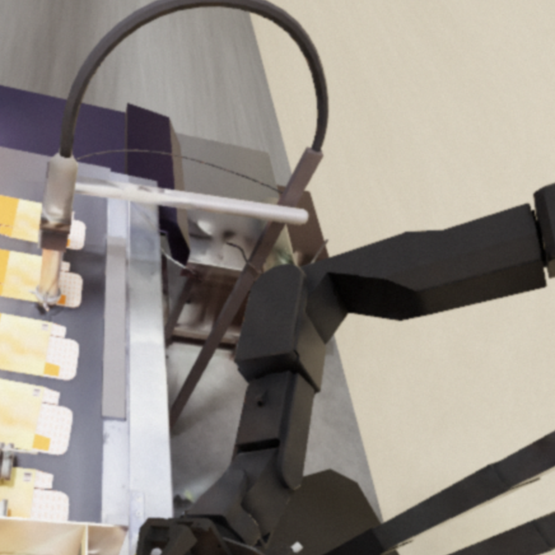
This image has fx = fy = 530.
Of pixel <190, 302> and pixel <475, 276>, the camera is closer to pixel <475, 276>.
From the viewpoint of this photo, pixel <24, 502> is sixty-six centimetres away.
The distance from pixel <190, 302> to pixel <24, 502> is one hundred seventeen centimetres.
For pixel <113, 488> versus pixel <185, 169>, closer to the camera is pixel <113, 488>.
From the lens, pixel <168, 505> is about seventy-six centimetres away.
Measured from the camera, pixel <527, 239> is sixty-eight centimetres away.
